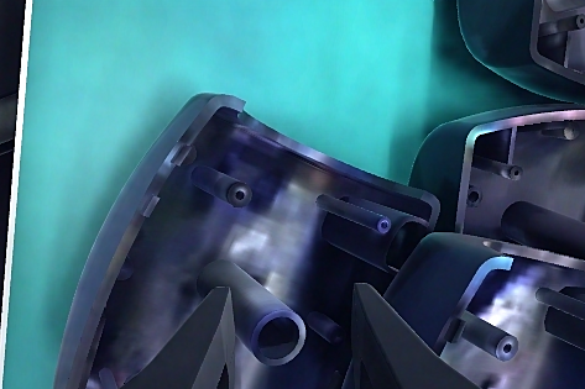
hmm, point (140,282)... left of my hand or right?
=> left
How much approach distance remains between the fingertips and point (140,282)? Round it. Say it as you would aloud.
=> three inches
Which side of the fingers is point (482,359) on, and how far over? Round it. Say it as you would aloud.
=> three inches right
